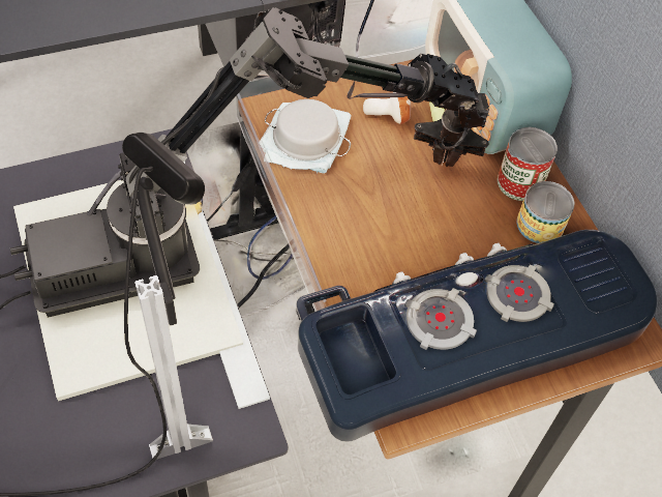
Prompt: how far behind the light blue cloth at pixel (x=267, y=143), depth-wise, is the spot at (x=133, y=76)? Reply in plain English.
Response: by 1.00 meters

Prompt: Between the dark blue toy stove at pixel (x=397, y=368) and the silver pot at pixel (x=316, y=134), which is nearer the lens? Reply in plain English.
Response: I'd say the dark blue toy stove.

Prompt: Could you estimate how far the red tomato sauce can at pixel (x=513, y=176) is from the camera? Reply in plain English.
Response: Its depth is about 1.28 meters.

